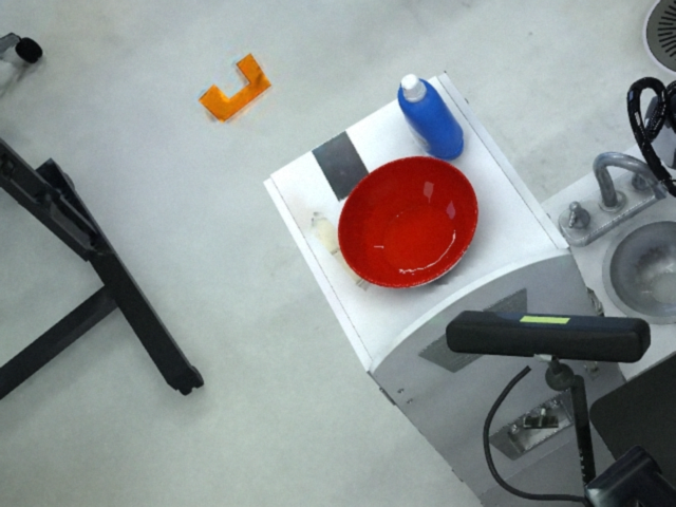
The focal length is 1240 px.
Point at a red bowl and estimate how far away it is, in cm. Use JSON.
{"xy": [438, 208], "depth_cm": 139.4}
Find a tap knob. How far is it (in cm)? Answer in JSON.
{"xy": [577, 213], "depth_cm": 170.5}
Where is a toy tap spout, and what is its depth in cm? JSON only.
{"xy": [612, 157], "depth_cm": 160.2}
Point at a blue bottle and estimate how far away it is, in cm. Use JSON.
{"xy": [432, 134], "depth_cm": 137.1}
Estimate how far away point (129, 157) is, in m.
2.677
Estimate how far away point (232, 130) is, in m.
2.614
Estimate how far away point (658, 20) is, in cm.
238.0
